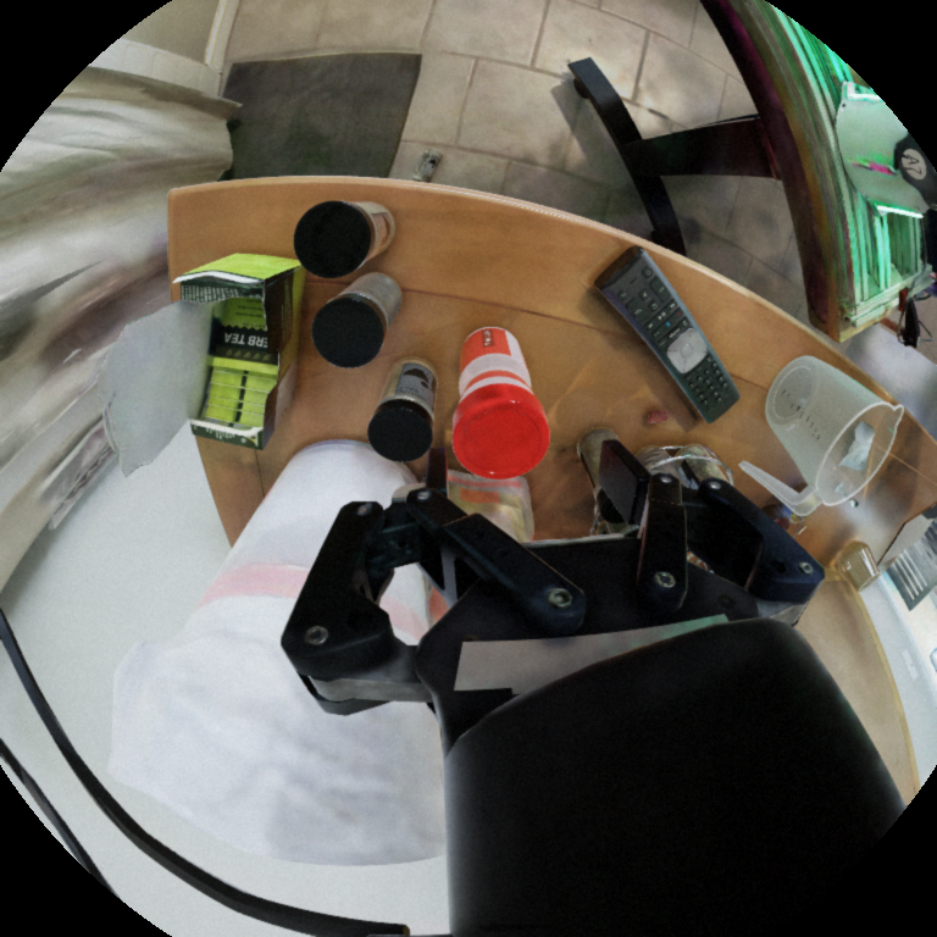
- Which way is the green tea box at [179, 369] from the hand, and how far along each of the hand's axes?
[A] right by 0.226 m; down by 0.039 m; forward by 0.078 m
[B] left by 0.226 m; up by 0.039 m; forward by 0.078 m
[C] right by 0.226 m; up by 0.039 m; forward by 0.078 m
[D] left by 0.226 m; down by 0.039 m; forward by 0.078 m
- B
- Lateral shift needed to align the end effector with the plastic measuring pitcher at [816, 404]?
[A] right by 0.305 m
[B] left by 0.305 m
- A
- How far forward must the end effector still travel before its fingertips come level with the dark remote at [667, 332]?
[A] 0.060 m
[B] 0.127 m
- B
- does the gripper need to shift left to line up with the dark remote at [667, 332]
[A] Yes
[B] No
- B
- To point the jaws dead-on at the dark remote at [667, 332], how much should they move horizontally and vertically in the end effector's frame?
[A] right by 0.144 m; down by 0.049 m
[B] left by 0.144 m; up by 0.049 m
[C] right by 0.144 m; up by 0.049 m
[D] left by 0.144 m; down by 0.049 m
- C
